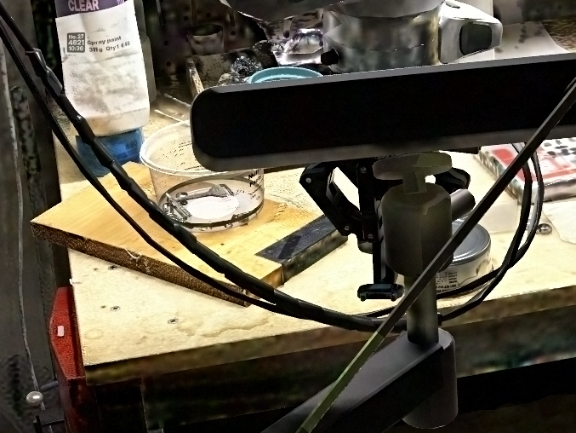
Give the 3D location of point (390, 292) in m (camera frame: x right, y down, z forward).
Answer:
(0.077, 0.058, 1.270)

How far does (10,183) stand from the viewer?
195.7 cm

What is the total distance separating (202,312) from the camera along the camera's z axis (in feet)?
4.589

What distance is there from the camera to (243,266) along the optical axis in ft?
4.676

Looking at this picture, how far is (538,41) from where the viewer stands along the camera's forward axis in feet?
6.111

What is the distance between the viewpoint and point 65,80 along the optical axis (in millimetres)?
1594

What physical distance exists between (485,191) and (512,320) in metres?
0.192

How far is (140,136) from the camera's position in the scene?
1.662 meters

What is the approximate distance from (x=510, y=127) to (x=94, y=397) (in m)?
0.803

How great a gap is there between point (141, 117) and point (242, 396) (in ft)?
1.198

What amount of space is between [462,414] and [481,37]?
20.01 inches

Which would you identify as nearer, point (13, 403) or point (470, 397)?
point (470, 397)

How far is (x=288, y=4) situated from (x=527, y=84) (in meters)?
0.486

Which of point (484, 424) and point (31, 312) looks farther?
point (31, 312)

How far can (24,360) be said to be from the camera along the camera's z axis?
2.034 meters

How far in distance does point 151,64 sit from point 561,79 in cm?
116.5

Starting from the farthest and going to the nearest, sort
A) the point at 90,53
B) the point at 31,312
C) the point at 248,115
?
the point at 31,312, the point at 90,53, the point at 248,115

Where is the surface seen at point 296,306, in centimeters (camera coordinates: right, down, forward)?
(0.5, 5.6, 103.5)

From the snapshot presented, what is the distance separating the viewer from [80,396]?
1394 mm

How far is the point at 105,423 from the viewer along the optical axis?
135.9cm

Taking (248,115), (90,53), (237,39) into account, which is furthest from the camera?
(237,39)

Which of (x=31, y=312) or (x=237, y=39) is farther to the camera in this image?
(x=31, y=312)

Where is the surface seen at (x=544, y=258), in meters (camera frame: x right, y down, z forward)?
(0.219, 0.036, 1.431)
